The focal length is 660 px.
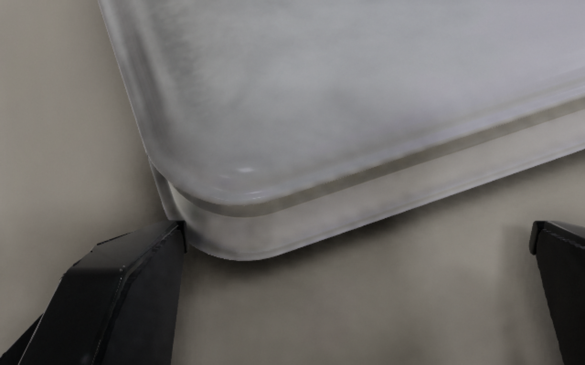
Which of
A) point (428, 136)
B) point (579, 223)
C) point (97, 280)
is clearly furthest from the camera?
point (579, 223)

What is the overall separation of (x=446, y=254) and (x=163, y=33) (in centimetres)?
6.0

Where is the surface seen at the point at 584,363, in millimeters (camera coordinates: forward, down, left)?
(87, 24, -38)

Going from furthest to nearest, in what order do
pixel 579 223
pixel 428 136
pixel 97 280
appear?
pixel 579 223 > pixel 428 136 > pixel 97 280

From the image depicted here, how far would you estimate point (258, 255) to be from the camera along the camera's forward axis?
105 mm

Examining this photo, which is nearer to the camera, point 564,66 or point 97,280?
point 97,280

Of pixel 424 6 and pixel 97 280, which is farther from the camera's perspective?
pixel 424 6

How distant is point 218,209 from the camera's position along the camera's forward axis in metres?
0.095

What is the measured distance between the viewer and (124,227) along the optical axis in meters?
0.120

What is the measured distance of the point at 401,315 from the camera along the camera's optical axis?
11.0 cm

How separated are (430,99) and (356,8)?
0.063 feet

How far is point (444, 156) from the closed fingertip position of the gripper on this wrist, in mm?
18

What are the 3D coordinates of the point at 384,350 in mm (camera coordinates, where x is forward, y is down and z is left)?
(107, 27, -15)

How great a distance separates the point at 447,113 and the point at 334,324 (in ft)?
0.130

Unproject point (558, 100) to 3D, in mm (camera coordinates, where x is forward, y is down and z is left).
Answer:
(98, -12, -39)

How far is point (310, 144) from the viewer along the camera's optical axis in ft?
0.300

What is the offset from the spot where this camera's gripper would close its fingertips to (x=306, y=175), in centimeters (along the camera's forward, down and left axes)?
(-1.4, -1.0, 0.9)

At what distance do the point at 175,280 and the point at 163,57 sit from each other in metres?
0.033

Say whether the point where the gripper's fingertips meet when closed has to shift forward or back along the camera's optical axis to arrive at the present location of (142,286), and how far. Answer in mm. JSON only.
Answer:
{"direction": "back", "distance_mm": 27}

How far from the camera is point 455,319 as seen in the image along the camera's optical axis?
109 mm

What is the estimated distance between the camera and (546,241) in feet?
0.327

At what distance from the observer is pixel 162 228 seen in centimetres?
9.7

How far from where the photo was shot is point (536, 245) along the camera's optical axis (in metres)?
0.104

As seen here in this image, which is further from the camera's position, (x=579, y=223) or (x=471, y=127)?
(x=579, y=223)

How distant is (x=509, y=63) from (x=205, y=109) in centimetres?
4.5

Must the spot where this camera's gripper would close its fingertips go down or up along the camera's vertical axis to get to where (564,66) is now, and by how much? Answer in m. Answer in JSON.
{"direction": "up", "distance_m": 0.026}

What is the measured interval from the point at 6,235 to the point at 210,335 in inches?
1.68
